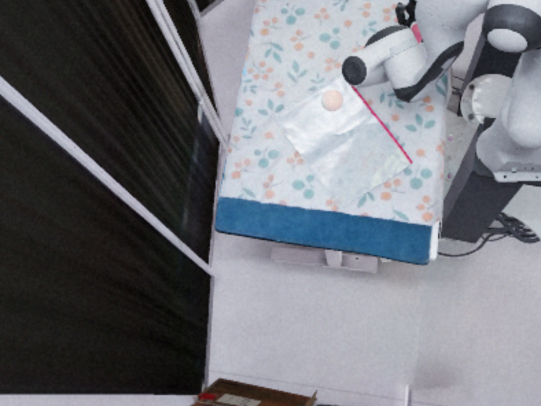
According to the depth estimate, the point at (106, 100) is 4.5 ft from the camera.
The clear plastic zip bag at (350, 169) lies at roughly 5.6 ft from the camera.
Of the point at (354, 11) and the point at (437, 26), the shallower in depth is the point at (437, 26).
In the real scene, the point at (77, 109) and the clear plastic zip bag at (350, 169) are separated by 2.6 ft, point to point.
